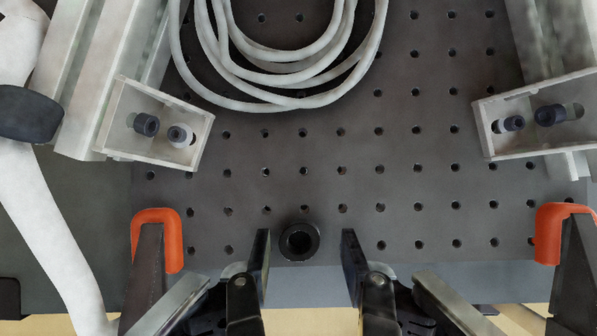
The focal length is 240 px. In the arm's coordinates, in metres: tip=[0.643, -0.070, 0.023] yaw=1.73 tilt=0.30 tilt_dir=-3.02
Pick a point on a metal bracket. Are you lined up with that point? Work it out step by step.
Metal bracket: pixel (169, 129)
Spot straight below the gripper: (304, 235)
Offset right in the picture ≈ -0.081 m
Offset up in the picture ≈ 0.069 m
Picture right, in the arm's axes = (cos(yaw), sin(yaw)) = (cos(1.73), sin(1.73)) = (-0.159, 0.987)
Picture up, in the arm's axes = (-sin(yaw), cos(yaw)) = (-0.987, -0.159)
Move = offset right * picture right + offset up * picture up = -0.081 * (-0.159, 0.987) + 0.069 * (-0.987, -0.159) = (-0.055, -0.091) m
New position = tip + move = (0.643, -0.070) + (-0.055, -0.091) = (0.588, -0.161) m
Length of the move = sqrt((-0.055)^2 + (-0.091)^2) = 0.106 m
Lined up (within 0.02 m)? 0.106 >= 0.02, so no
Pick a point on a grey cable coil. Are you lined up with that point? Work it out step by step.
Grey cable coil: pixel (254, 53)
Spot straight below the gripper: (304, 235)
Offset right in the picture ≈ -0.030 m
Offset up in the picture ≈ 0.112 m
Picture right, in the arm's axes = (cos(yaw), sin(yaw)) = (cos(1.73), sin(1.73)) = (-0.159, 0.987)
Picture up, in the arm's axes = (-sin(yaw), cos(yaw)) = (-0.987, -0.159)
Move = offset right * picture right + offset up * picture up = -0.030 * (-0.159, 0.987) + 0.112 * (-0.987, -0.159) = (-0.106, -0.047) m
New position = tip + move = (0.643, -0.070) + (-0.106, -0.047) = (0.537, -0.117) m
Length of the move = sqrt((-0.106)^2 + (-0.047)^2) = 0.116 m
Lined up (within 0.02 m)? 0.116 >= 0.02, so no
